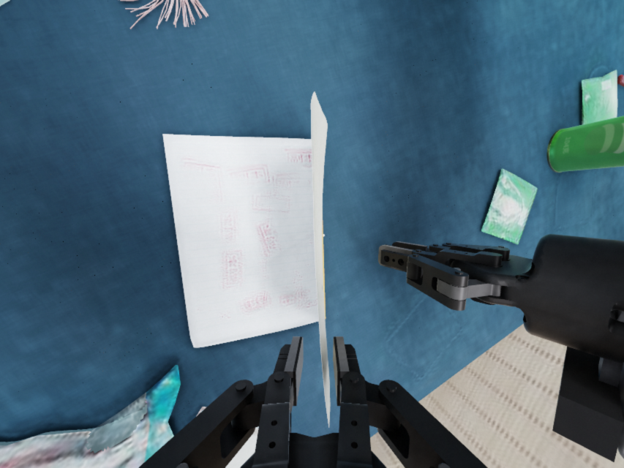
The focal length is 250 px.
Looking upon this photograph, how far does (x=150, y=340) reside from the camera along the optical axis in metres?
0.255

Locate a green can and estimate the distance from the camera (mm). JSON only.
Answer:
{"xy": [589, 151], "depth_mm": 341}

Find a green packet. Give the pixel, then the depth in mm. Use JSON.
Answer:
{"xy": [508, 224], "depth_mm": 373}

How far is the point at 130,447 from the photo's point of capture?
23.2 cm

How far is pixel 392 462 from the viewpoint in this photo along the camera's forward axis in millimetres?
604

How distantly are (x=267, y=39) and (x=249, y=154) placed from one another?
11.1cm

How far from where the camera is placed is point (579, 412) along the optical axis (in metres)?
0.137

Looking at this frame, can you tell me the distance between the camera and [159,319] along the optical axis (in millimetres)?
255

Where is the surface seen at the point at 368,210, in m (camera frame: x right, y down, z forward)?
(0.070, -0.029, 0.306)

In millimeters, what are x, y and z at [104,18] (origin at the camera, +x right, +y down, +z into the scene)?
(-164, -172, 208)

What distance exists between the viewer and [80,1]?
0.662 ft

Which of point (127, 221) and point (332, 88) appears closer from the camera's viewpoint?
point (127, 221)

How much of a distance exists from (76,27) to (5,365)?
28.3 cm

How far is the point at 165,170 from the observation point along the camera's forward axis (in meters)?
0.236

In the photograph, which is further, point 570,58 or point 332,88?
point 570,58

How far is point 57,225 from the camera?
0.220 metres

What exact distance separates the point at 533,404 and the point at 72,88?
86.6 centimetres

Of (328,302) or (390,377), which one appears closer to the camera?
(328,302)

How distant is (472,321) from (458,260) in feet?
0.875
